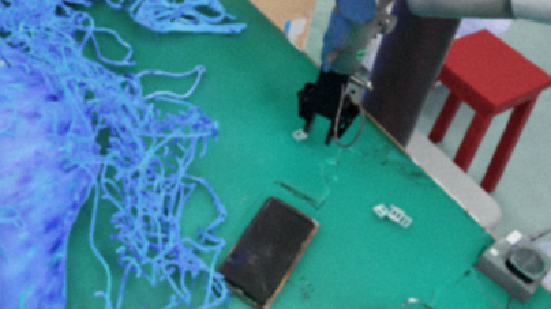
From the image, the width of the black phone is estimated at 0.08 m.
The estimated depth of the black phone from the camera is 0.81 m.
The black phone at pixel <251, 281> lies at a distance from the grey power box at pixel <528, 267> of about 0.36 m.
